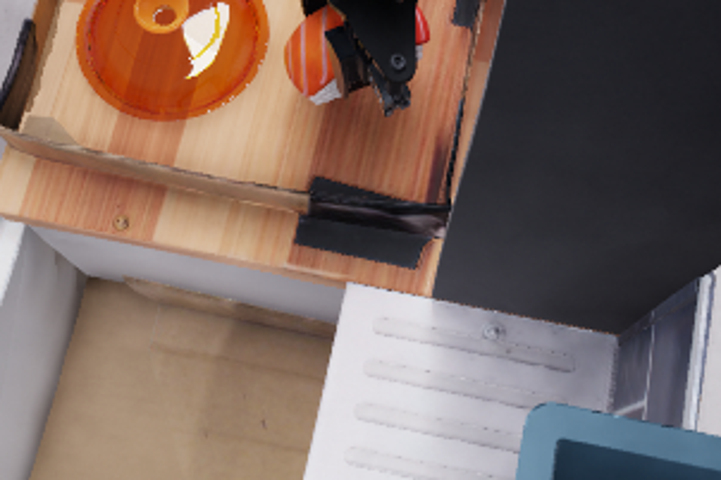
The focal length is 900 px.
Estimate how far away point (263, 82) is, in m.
0.40
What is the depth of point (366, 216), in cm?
37.3
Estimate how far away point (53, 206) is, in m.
0.39
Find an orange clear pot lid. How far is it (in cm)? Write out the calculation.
Location: (132, 46)
Edges: (76, 37), (269, 37)
Size in the image = 269 - 76 = 193 px
Actual size ≈ 8.7 cm
Distance from the camera = focal length × actual size / size in the image = 900 × 8.7 / 193 = 40.6 cm
